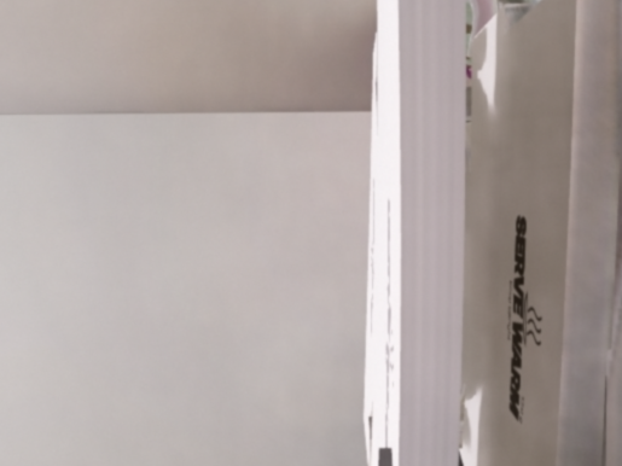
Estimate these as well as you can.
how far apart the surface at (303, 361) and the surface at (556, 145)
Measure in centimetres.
I get 47.6 cm.

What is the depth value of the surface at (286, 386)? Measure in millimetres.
Close to 572 mm.

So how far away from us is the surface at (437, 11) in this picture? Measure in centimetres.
Depth: 8.2 cm.

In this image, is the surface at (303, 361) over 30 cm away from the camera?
Yes

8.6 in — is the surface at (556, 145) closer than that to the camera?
Yes

